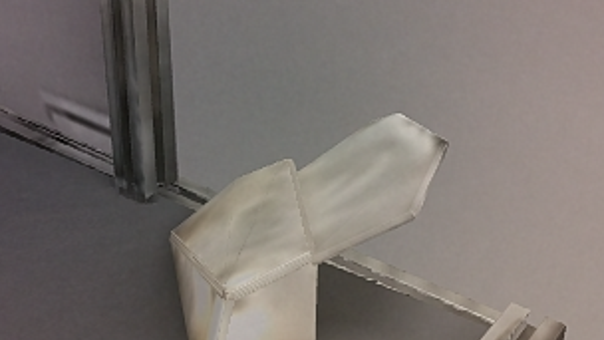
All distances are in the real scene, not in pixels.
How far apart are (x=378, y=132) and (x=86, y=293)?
18.7 centimetres

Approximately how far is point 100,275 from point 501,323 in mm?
226

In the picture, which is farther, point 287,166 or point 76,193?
point 76,193

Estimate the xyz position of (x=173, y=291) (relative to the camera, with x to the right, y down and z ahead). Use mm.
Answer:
(-72, 68, 476)

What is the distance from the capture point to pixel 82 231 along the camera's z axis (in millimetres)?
527

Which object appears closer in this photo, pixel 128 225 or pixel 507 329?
pixel 507 329

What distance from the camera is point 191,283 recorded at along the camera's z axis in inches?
17.66

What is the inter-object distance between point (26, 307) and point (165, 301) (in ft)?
0.247

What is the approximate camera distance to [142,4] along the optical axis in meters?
0.492

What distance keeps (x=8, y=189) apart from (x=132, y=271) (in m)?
0.134

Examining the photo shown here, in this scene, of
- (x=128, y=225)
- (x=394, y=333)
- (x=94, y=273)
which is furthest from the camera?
(x=128, y=225)

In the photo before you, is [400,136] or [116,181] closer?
[400,136]

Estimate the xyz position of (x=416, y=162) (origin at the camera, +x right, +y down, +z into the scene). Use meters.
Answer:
(0.057, -0.004, 0.417)

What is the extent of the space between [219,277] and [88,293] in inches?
4.17

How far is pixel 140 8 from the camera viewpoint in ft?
1.612

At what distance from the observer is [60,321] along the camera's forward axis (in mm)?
452

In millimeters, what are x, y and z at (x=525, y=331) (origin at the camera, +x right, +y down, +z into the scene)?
(114, 82, 433)

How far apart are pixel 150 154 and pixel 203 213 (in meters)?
0.064

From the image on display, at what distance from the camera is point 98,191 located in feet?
1.866

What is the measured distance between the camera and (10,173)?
58.8 centimetres

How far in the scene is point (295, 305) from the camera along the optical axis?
1.331ft

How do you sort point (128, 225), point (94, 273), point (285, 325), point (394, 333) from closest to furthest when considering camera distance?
point (285, 325), point (394, 333), point (94, 273), point (128, 225)

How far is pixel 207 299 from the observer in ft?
1.357
